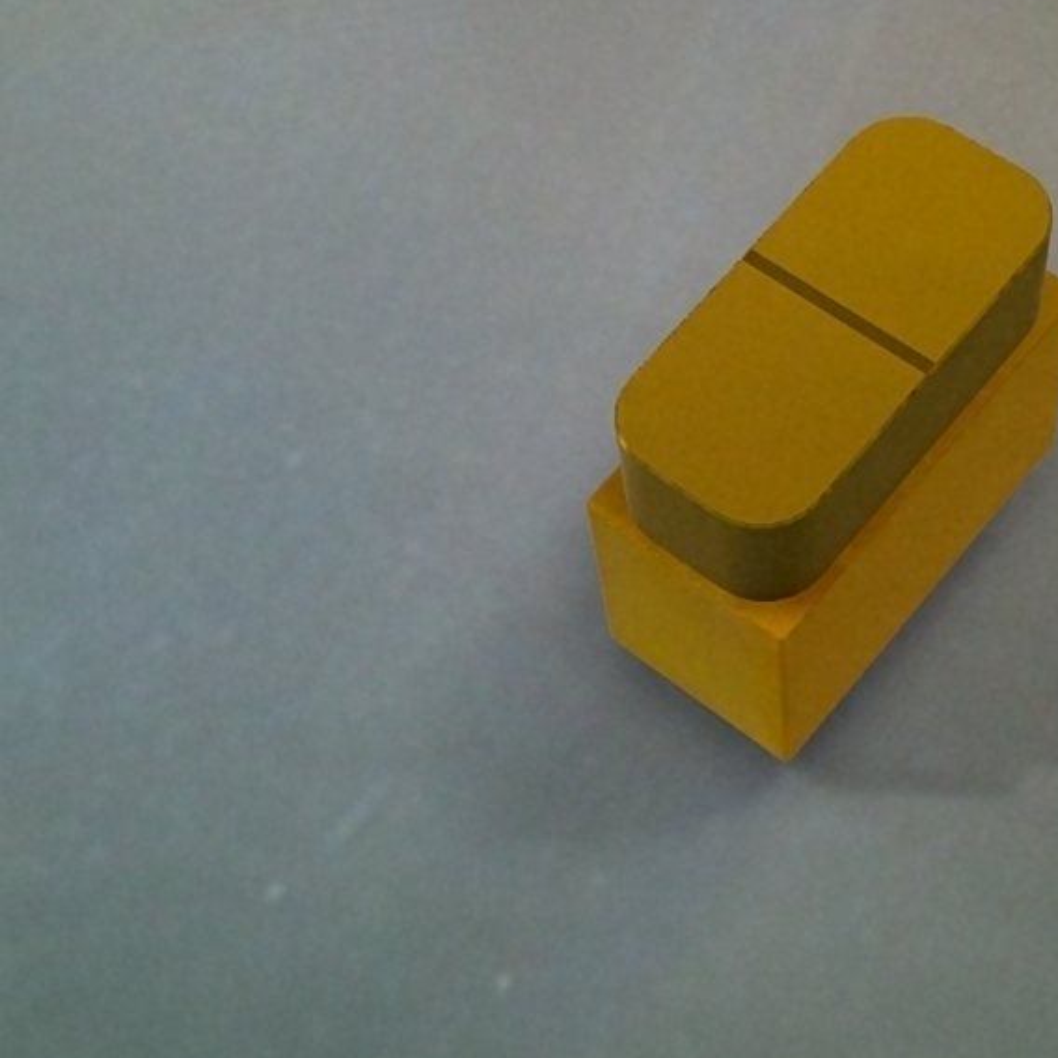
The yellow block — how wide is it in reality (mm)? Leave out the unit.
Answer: 82
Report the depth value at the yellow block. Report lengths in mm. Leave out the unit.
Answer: 265
